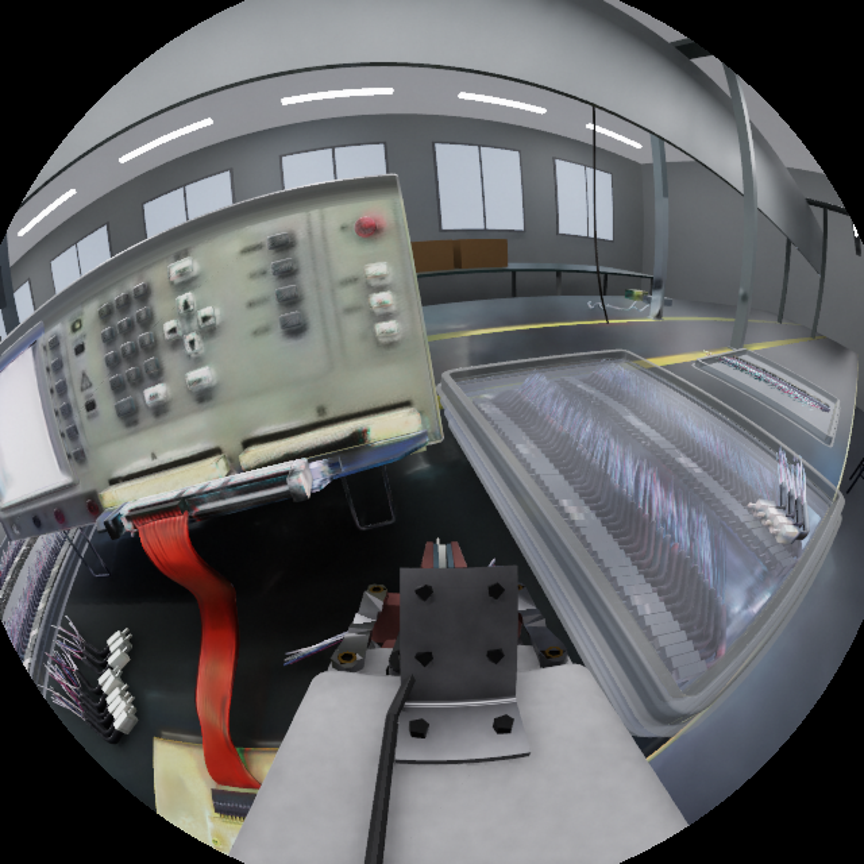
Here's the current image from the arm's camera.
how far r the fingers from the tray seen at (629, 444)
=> approx. 181 mm
